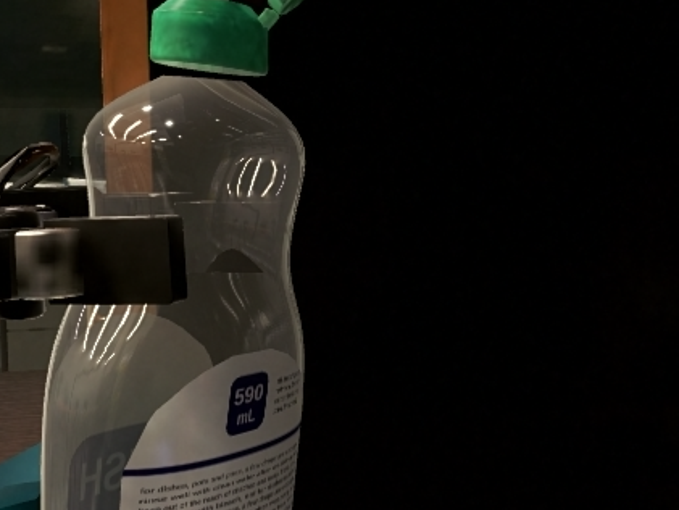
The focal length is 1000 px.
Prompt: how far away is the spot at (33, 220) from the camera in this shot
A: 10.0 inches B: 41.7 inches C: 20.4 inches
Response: A

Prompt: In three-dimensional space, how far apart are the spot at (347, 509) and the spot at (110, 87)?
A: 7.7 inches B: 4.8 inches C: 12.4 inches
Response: C

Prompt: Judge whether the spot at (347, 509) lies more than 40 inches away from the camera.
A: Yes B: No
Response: B

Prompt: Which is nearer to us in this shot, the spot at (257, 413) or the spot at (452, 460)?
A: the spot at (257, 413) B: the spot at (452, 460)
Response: A

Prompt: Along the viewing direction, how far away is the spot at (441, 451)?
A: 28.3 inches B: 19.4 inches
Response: A

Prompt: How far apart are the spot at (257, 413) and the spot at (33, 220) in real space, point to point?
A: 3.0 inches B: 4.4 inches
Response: A

